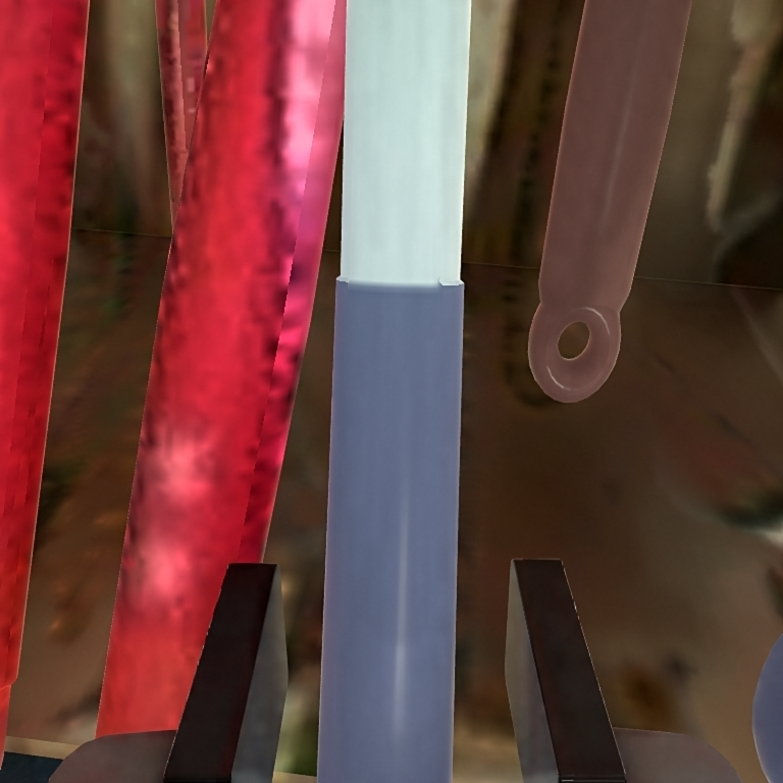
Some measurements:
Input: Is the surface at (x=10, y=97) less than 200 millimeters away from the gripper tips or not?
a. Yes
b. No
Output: a.
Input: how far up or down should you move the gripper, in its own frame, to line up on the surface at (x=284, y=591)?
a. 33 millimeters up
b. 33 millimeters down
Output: b.
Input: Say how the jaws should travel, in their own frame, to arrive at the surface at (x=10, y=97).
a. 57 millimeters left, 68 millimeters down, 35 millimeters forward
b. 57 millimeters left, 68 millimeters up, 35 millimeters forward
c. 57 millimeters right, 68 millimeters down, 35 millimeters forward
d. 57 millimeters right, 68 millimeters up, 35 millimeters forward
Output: b.
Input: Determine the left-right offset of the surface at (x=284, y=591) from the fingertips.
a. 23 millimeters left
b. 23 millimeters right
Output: a.
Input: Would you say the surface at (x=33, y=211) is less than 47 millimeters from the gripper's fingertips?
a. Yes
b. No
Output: b.
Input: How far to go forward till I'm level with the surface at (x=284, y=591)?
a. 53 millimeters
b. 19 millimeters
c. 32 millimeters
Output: a.
